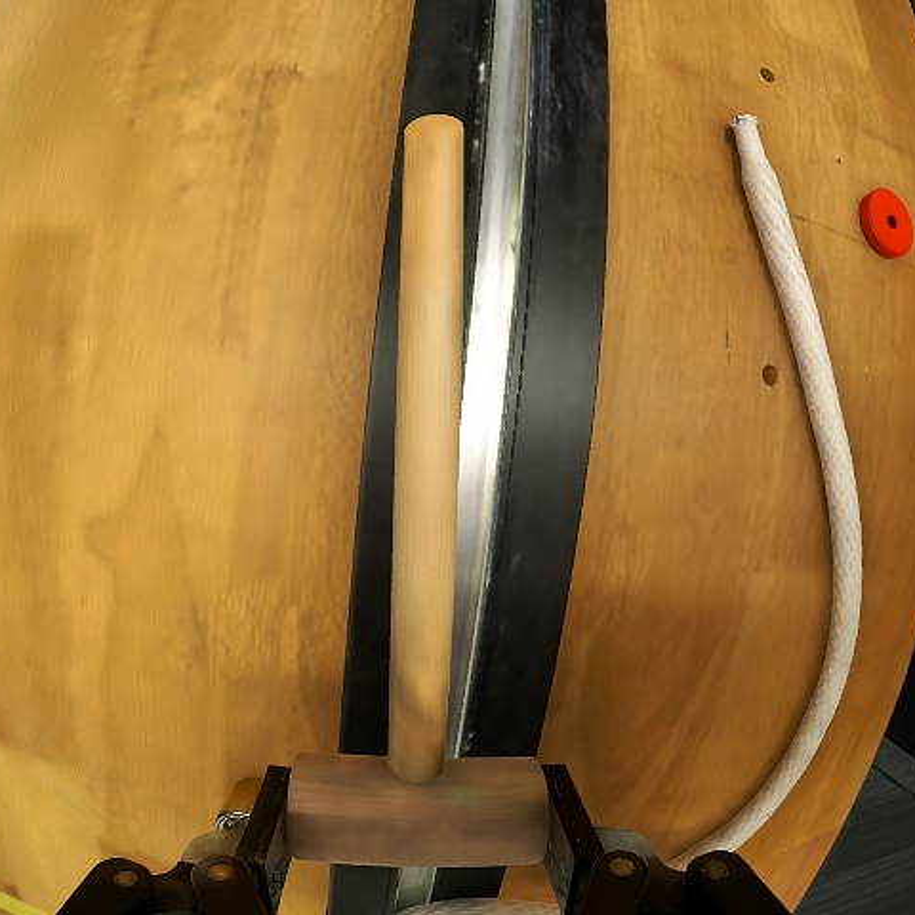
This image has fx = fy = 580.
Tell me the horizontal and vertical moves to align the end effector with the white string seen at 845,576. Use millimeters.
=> Right 204 mm, then up 24 mm.
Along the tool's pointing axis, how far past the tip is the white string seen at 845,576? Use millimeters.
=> 77 mm.
